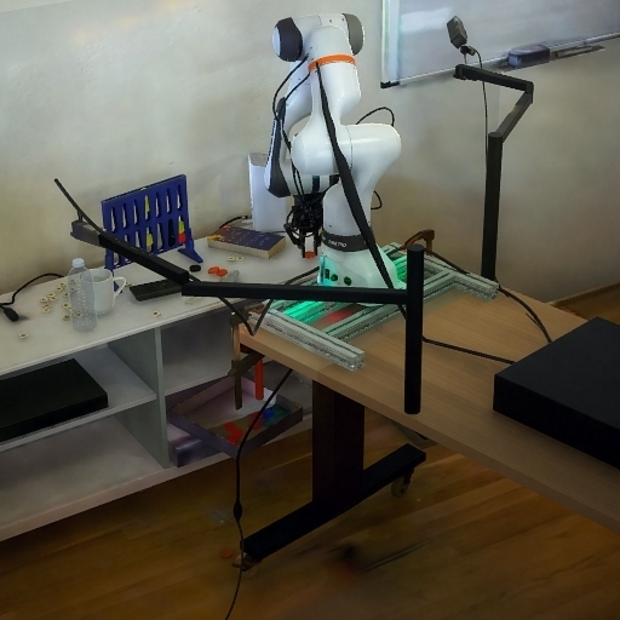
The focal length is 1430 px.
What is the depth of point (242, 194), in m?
4.109
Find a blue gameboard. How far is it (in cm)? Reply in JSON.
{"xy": [166, 189], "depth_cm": 378.8}
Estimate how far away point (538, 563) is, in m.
3.718
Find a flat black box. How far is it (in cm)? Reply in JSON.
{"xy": [79, 389], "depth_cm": 371.8}
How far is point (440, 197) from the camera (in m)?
4.493
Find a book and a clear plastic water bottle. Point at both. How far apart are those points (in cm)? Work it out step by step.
Book: pixel (228, 235), depth ≈ 398.9 cm
Clear plastic water bottle: pixel (85, 319), depth ≈ 355.2 cm
Gap in the image plane ≈ 40.1 cm
Depth gap = 398.9 - 355.2 = 43.7 cm
Total distance = √(gap in the image plane² + depth gap²) = √(40.1² + 43.7²) = 59.3 cm
